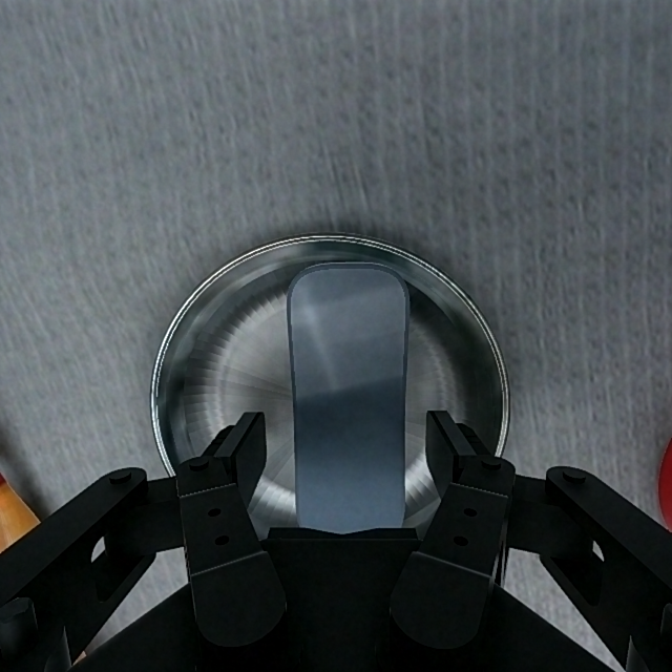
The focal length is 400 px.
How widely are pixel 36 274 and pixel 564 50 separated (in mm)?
214

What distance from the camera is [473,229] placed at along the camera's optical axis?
152 mm

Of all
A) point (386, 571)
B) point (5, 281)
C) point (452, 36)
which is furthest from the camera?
point (5, 281)

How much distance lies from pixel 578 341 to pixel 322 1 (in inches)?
6.15

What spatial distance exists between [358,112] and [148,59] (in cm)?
7.8

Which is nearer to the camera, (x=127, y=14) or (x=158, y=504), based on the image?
(x=158, y=504)

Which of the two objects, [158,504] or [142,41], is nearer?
[158,504]

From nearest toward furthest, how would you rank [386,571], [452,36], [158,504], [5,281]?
[386,571], [158,504], [452,36], [5,281]

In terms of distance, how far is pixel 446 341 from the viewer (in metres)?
0.16

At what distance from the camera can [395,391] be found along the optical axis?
13.0cm

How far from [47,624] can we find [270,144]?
0.481 ft

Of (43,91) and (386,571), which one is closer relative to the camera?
(386,571)

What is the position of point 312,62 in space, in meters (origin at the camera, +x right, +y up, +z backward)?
(-0.008, 0.097, -0.142)

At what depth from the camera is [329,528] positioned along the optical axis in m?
0.14

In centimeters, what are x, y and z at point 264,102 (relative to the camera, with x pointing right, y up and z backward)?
(-2.6, 8.5, -14.5)

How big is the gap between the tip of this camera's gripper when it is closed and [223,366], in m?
0.06

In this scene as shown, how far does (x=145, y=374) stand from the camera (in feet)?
0.55

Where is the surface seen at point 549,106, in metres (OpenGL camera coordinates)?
(0.076, 0.081, -0.143)

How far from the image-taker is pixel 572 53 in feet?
0.46

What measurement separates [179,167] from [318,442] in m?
0.11

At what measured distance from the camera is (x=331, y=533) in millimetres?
84

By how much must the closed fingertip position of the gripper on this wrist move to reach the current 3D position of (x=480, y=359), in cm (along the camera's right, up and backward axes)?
(5.1, 2.9, -0.1)

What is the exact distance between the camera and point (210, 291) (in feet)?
0.48

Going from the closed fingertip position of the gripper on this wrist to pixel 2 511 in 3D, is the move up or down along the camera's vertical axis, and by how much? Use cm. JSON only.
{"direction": "down", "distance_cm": 3.4}

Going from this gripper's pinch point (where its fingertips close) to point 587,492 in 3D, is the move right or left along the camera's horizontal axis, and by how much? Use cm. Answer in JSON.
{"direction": "right", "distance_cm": 5.5}

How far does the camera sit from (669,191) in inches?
5.81

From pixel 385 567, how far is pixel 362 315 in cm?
7.0
